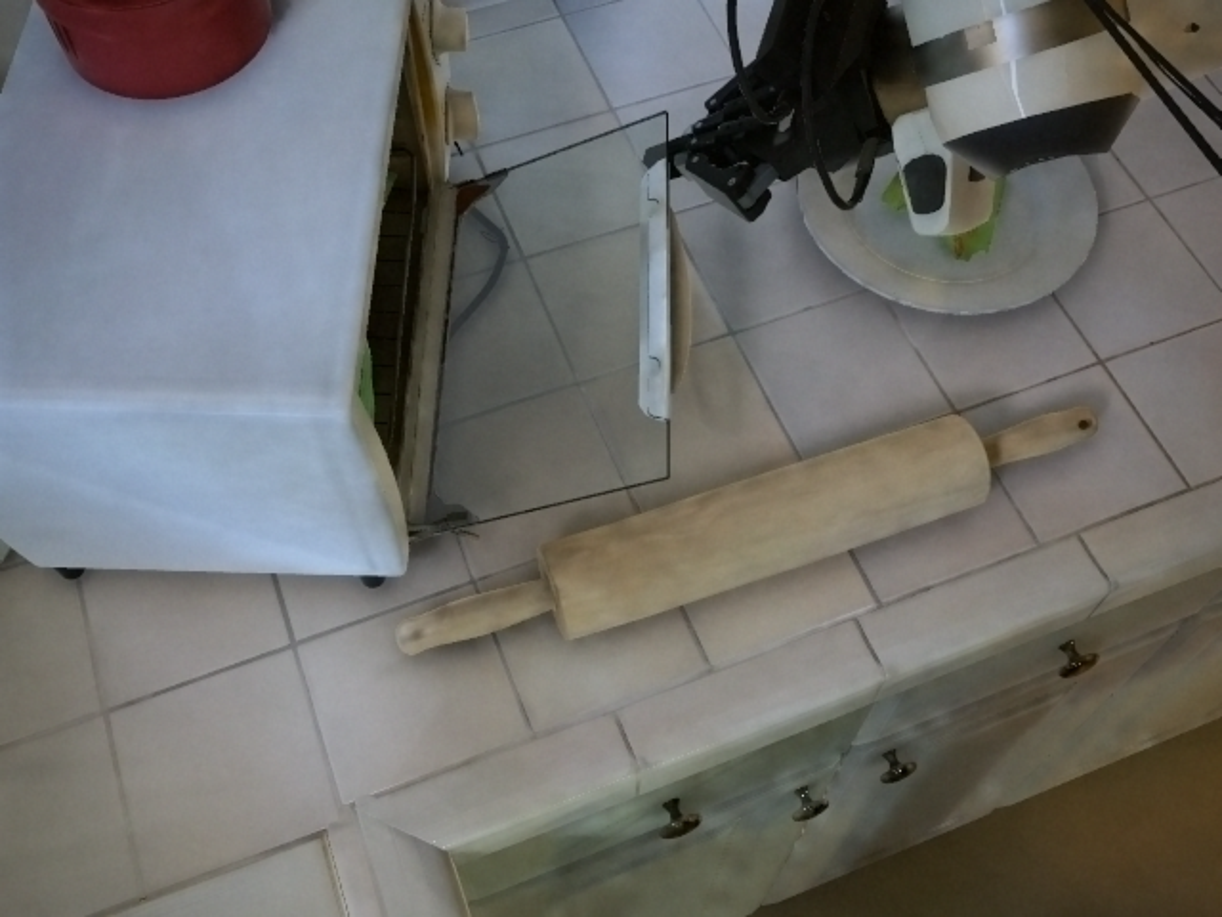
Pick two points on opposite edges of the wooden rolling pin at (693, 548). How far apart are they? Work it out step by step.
Real size ≈ 45.0 cm
Edge pixels: (397, 643), (1097, 419)
Size in the image = sqrt((1097 - 397)^2 + (643 - 419)^2) = 735 px
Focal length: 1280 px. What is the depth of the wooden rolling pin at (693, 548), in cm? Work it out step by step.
Depth = focal length * real size / size in the image = 1280 * 45.0 / 735 = 78.4 cm
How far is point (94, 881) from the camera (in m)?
0.69
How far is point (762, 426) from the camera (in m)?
0.84
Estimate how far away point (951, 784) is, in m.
1.23
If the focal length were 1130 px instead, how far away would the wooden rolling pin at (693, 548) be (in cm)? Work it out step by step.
Depth = focal length * real size / size in the image = 1130 * 45.0 / 735 = 69.2 cm
